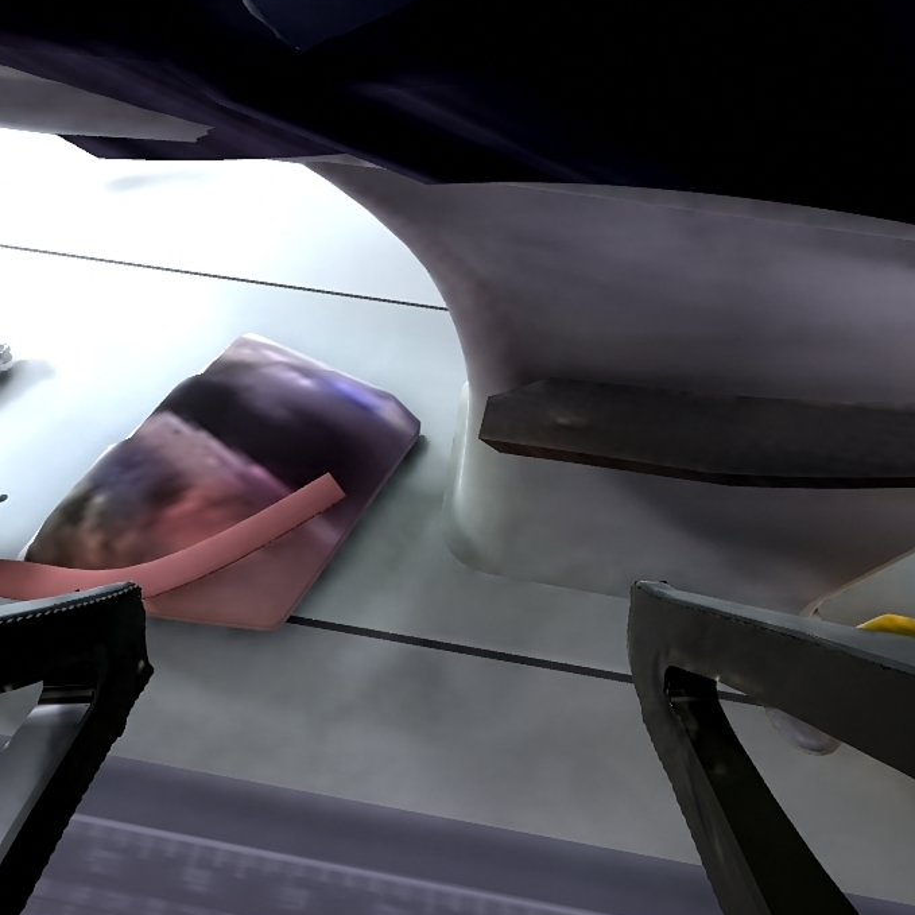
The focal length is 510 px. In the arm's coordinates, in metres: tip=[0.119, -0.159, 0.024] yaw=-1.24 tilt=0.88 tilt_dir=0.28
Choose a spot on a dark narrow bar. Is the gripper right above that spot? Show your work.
Dark narrow bar: at (764, 446)
Where the gripper would land: (386, 723)
Error right in the picture ≈ 0.071 m
Error up in the picture ≈ 0.032 m
Picture right, in the arm's axes = (cos(yaw), sin(yaw)) = (cos(-1.24), sin(-1.24)) = (0.325, -0.946)
Picture up, in the arm's axes = (-sin(yaw), cos(yaw)) = (0.946, 0.325)
Move = error right × picture right + error up × picture up = 0.071 × (0.325, -0.946) + 0.032 × (0.946, 0.325) = (0.053, -0.057) m
Goal = tip + move = (0.119, -0.159) + (0.053, -0.057) = (0.172, -0.216) m
Length of the move = √(0.053² + (-0.057)²) = 0.078 m
Lined up (within 0.02 m)? 0.078 ≥ 0.02, so no
